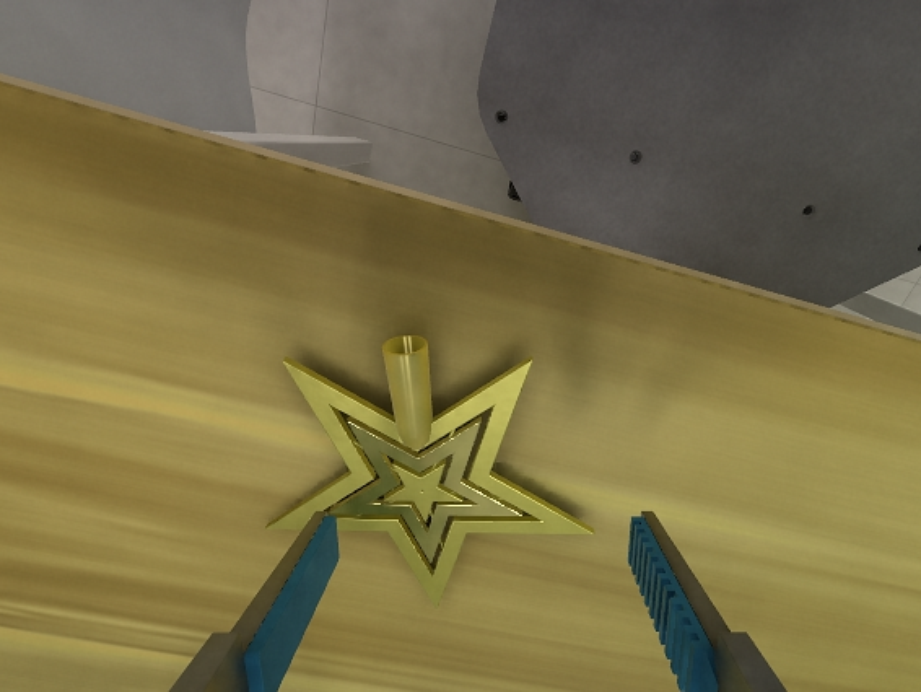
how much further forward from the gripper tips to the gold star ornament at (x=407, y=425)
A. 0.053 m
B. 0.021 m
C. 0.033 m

C. 0.033 m

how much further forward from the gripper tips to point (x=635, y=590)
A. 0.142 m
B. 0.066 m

B. 0.066 m

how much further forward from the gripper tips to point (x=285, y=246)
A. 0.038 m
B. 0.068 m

A. 0.038 m

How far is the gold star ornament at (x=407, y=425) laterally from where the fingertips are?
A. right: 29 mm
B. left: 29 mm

B. left: 29 mm

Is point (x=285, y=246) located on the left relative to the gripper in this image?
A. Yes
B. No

A. Yes

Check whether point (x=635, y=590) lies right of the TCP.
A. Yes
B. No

A. Yes

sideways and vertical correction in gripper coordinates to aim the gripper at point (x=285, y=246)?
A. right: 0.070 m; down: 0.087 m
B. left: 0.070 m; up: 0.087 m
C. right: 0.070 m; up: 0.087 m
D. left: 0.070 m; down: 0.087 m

B. left: 0.070 m; up: 0.087 m

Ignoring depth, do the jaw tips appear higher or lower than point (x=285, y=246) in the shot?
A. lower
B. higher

A. lower

